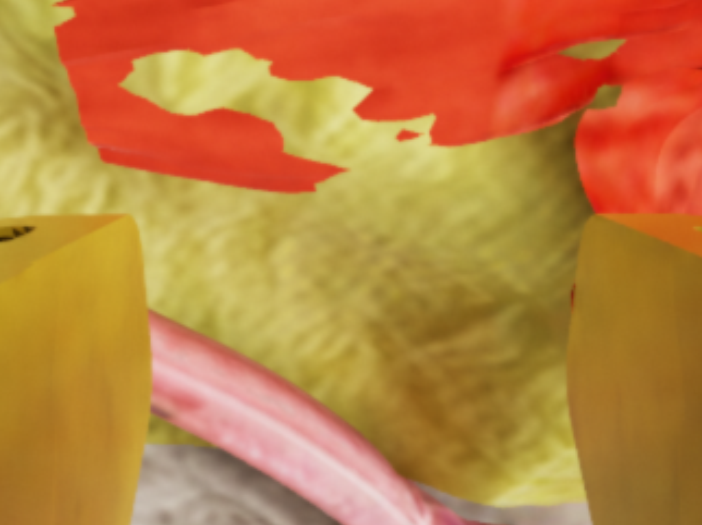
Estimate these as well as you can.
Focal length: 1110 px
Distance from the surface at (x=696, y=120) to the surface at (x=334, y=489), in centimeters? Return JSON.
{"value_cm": 7.7}
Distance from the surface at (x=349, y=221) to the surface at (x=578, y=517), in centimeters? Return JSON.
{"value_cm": 7.3}
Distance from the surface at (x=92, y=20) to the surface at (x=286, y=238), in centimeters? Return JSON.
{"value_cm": 4.5}
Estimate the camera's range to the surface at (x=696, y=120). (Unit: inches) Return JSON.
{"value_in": 4.8}
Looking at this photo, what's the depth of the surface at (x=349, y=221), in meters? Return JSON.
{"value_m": 0.145}
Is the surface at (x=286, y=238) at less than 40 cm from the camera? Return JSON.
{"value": true}
